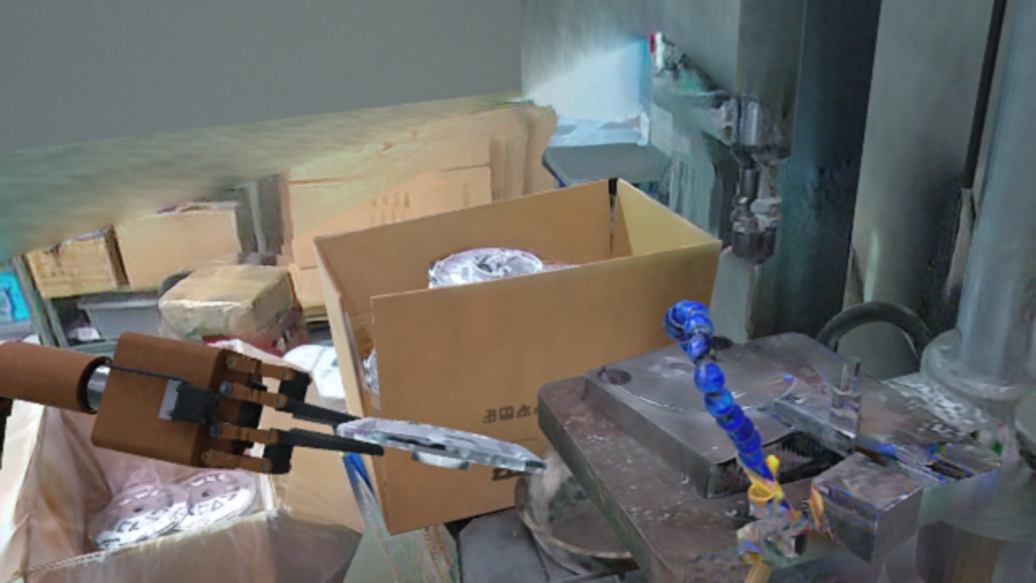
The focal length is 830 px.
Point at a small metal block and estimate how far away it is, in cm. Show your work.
Location: (855, 489)
Endpoints: (812, 477), (912, 534)
Size in the image = sqrt((912 - 812)^2 + (534 - 477)^2) = 115 px
Real size ≈ 6.7 cm
Distance = focal length * real size / size in the image = 830 * 6.7 / 115 = 48.4 cm
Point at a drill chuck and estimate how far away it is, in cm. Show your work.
Location: (760, 246)
Endpoints: (731, 247), (775, 247)
Size in the image = 775 - 731 = 44 px
Real size ≈ 2.8 cm
Distance = focal length * real size / size in the image = 830 * 2.8 / 44 = 52.8 cm
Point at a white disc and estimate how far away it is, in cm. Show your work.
Location: (458, 449)
Endpoints: (338, 426), (547, 468)
Size in the image = sqrt((547 - 338)^2 + (468 - 426)^2) = 213 px
Real size ≈ 13.4 cm
Distance = focal length * real size / size in the image = 830 * 13.4 / 213 = 52.2 cm
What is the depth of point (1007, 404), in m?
0.637
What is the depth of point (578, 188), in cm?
120.1
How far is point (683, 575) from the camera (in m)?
0.492
